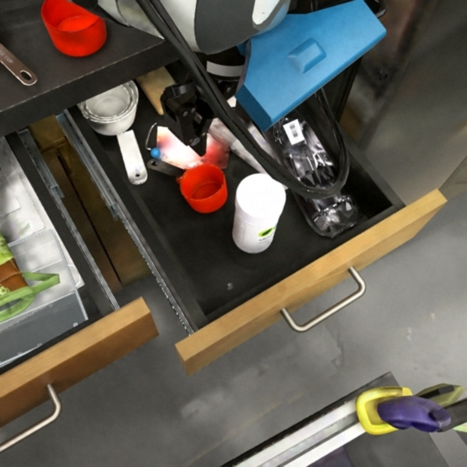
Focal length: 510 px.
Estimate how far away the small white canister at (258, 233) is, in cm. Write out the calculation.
True size ≈ 4.8 cm
Edges: (233, 228), (272, 237)
Apparent size = sqrt((272 - 233)^2 + (237 - 228)^2) = 40 px
Distance from the camera = focal length * true size / apparent size = 510 * 4.8 / 40 = 61.2 cm
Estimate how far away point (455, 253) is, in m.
1.434
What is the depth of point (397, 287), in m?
1.385
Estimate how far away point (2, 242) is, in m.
0.564
